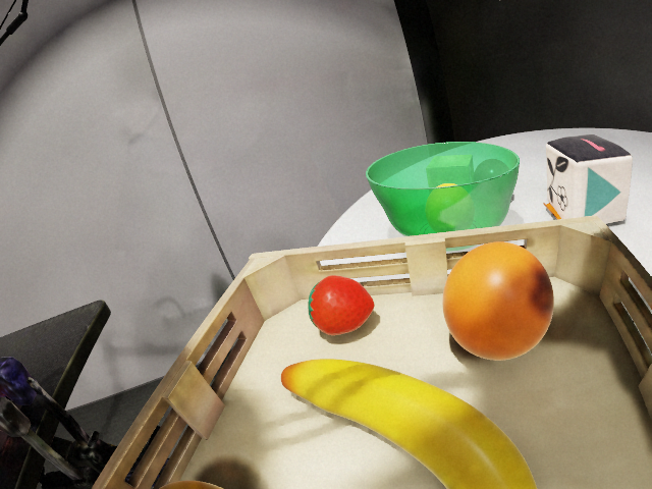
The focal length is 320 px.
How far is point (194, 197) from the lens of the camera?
1072 mm

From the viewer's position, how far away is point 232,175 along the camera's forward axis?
3.608 ft

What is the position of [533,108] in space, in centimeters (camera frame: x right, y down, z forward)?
(72.3, -47.4, 89.5)

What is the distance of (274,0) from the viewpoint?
914 mm

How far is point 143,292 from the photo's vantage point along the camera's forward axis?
1110 mm

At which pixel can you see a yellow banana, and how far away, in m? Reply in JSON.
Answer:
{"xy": [484, 452], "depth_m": 0.100}

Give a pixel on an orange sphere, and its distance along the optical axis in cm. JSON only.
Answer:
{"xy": [513, 292], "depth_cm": 14.1}

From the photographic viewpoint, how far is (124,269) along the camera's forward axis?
3.455ft

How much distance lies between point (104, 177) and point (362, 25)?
3.649 feet

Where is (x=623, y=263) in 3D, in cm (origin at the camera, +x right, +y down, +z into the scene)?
(19.3, 1.2, 14.6)

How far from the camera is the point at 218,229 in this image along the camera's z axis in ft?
3.764

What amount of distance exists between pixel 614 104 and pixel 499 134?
534 millimetres

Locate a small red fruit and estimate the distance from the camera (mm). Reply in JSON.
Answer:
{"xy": [335, 315], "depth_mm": 215}

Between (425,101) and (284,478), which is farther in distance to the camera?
(425,101)

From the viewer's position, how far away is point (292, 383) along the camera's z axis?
0.598 ft

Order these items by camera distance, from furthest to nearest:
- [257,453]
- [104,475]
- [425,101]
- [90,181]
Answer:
[425,101] > [90,181] > [257,453] > [104,475]

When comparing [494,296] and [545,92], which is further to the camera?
[545,92]

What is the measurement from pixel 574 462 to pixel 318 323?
0.609ft

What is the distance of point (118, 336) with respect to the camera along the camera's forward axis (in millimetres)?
1122

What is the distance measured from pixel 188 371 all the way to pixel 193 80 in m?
1.048
